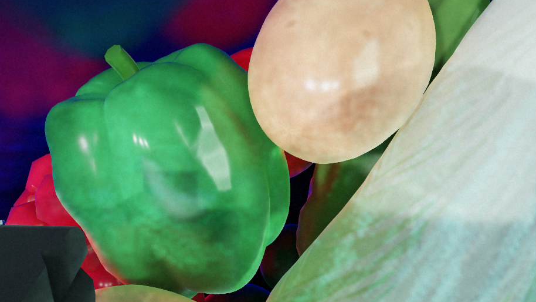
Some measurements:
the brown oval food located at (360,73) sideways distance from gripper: Right: 0.5 in
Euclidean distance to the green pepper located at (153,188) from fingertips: 3.5 in
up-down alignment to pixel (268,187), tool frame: Down: 1.7 in
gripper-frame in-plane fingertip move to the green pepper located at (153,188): Left: 1.7 in, down: 1.2 in
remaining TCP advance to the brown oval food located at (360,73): 3.1 in
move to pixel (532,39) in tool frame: Right: 2.5 in, up: 0.3 in, forward: 3.5 in
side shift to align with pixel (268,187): Left: 0.5 in
